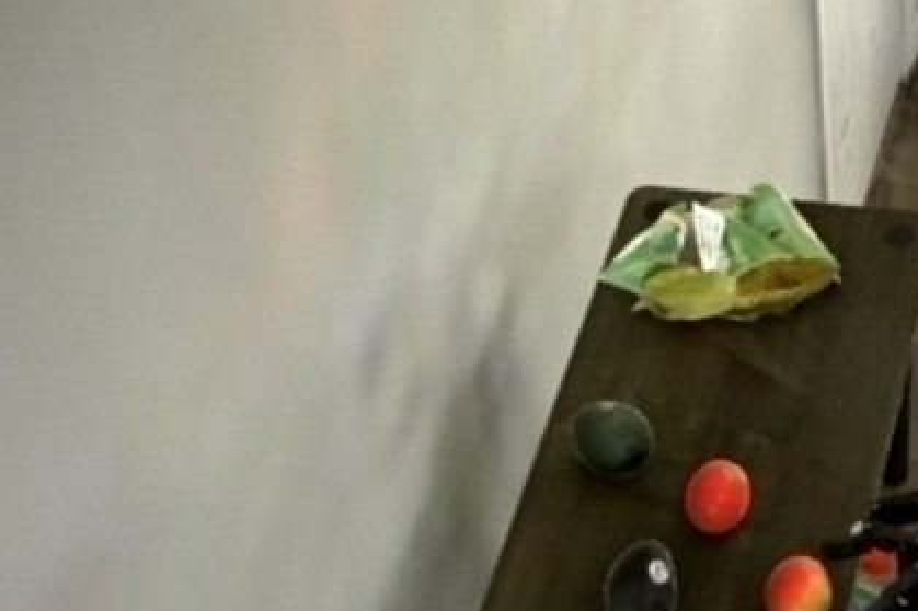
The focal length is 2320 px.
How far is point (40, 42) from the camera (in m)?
1.38
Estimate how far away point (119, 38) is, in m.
1.48
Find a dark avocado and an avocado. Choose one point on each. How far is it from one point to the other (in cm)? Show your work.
Dark avocado: pixel (651, 588), depth ≈ 186.6 cm
Avocado: pixel (612, 436), depth ≈ 197.7 cm
Offset across the image ≈ 12.5 cm
Depth offset = 197.7 - 186.6 = 11.1 cm
Straight-line distance = √(offset across the image² + depth offset²) = √(12.5² + 11.1²) = 16.7 cm
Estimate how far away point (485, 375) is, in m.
2.27
